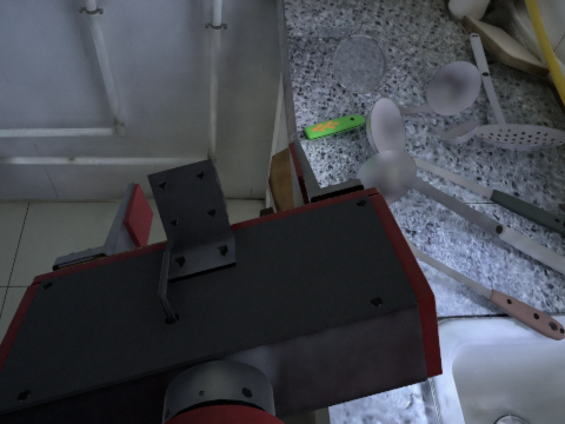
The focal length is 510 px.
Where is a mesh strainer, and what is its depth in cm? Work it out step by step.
Pixel: (357, 55)
Edges: (346, 37), (373, 90)
Size in pixels = sqrt((373 - 346)^2 + (90 - 37)^2) = 59 px
Real size: about 9.6 cm
Distance = focal length * real size / size in pixels = 510 * 9.6 / 59 = 83.0 cm
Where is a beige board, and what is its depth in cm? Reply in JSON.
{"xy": [498, 42], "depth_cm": 94.7}
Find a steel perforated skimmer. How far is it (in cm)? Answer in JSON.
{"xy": [514, 128], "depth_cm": 84.7}
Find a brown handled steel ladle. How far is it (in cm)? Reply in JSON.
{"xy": [542, 322], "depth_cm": 63.3}
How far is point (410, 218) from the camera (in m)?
0.717
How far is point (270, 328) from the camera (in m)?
0.172
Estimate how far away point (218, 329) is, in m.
0.176
